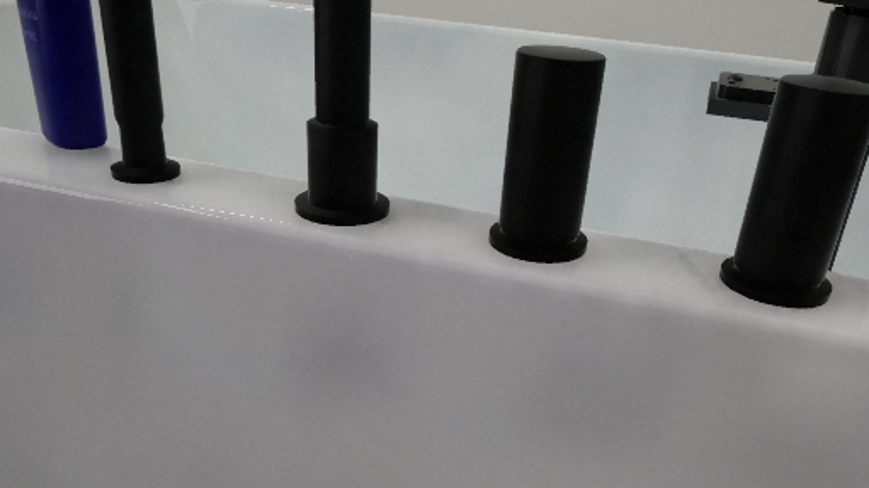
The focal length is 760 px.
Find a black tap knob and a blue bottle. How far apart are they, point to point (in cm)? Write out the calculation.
Black tap knob: pixel (551, 182), depth ≈ 31.8 cm
Blue bottle: pixel (58, 65), depth ≈ 40.1 cm
Offset in the image plane ≈ 26.0 cm
Depth offset = 40.1 − 31.8 = 8.3 cm
Distance = √(offset in the image plane² + depth offset²) = √(26.0² + 8.3²) = 27.3 cm
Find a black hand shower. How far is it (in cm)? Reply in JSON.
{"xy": [138, 70], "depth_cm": 36.5}
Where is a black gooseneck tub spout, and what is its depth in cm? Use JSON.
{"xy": [339, 165], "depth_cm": 34.6}
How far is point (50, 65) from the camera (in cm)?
40.2
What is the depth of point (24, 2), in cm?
39.6
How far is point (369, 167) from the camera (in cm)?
35.4
